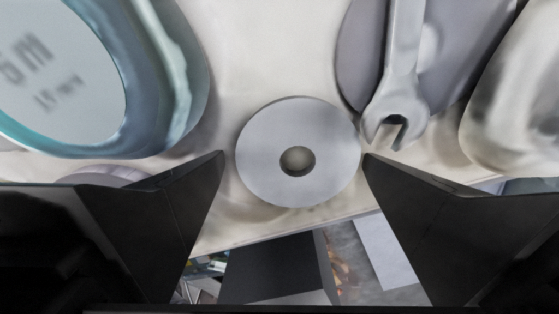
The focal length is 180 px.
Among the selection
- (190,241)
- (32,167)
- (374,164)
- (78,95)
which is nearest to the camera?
(78,95)

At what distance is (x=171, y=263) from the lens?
0.216 feet

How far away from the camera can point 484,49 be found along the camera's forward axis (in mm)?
79

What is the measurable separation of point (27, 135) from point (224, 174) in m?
0.08

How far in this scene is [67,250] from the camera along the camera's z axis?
0.04 m

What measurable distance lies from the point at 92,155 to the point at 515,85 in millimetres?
166

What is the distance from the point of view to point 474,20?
74 mm

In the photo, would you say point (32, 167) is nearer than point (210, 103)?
No

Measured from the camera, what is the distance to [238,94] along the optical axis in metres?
0.10

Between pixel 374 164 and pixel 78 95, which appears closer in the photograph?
pixel 78 95

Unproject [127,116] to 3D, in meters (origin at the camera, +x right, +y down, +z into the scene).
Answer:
(-0.051, -0.014, 0.060)

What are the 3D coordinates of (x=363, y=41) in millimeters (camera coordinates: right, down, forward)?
(37, -51, 78)

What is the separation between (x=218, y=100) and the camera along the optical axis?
97 mm

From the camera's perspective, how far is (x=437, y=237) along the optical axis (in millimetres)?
64

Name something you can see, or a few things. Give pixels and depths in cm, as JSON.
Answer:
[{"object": "small silver wrench", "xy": [413, 107], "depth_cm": 8.1}]

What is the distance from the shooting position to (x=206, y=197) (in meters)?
0.09

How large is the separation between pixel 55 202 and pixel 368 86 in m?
0.11

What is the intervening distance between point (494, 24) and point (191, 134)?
15.3 centimetres
